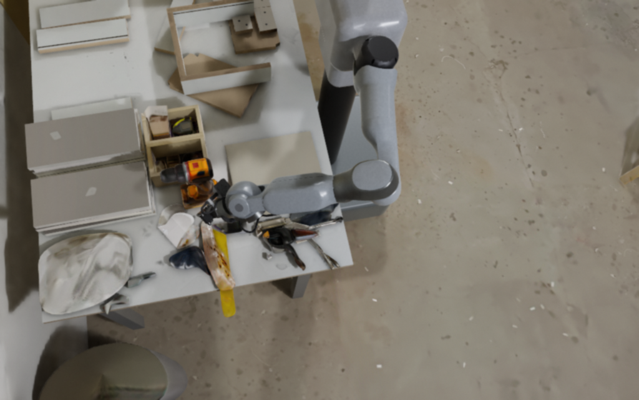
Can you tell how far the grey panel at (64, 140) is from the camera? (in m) 1.62 metres
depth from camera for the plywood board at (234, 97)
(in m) 1.80 metres
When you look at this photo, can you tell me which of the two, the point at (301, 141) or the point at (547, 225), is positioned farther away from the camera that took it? the point at (547, 225)
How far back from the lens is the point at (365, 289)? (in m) 2.54 metres
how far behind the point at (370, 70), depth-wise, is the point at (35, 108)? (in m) 0.38 metres
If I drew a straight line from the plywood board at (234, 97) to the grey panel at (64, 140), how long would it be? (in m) 0.54 metres
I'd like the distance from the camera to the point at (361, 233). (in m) 2.63 metres
